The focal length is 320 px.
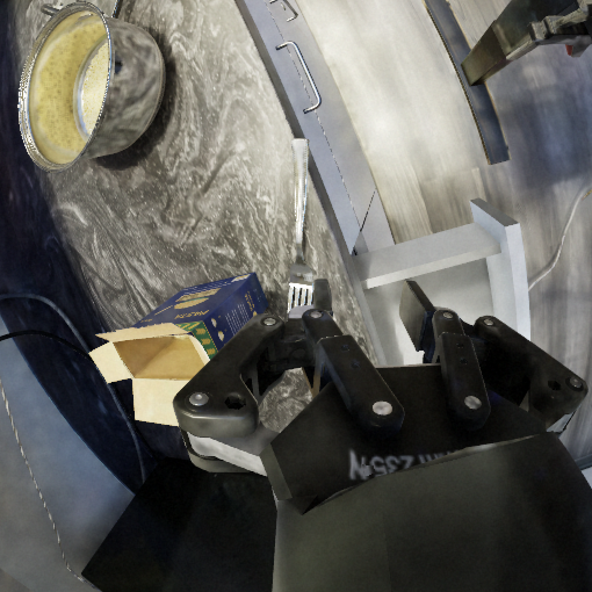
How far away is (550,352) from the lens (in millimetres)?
1118

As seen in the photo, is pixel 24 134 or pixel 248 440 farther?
pixel 24 134

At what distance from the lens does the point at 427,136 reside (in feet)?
3.052

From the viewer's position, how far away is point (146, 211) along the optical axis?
344mm

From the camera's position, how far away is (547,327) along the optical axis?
1.080 m

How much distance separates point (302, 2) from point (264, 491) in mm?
1430

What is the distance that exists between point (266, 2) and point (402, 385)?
579 mm

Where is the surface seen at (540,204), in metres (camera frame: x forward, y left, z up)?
(0.896, -0.901, 0.327)

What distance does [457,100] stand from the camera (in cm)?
83.9

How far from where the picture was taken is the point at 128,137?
0.267 meters

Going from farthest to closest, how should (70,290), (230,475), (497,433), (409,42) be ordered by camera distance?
(409,42) → (230,475) → (70,290) → (497,433)

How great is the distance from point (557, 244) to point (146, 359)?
1.352 m

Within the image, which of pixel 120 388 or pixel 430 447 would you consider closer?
pixel 430 447

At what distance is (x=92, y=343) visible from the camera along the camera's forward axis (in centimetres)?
50.7

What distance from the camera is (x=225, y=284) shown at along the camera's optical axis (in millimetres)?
327

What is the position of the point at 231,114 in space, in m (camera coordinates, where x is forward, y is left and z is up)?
(0.268, 0.063, 0.174)

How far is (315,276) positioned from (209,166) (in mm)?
158
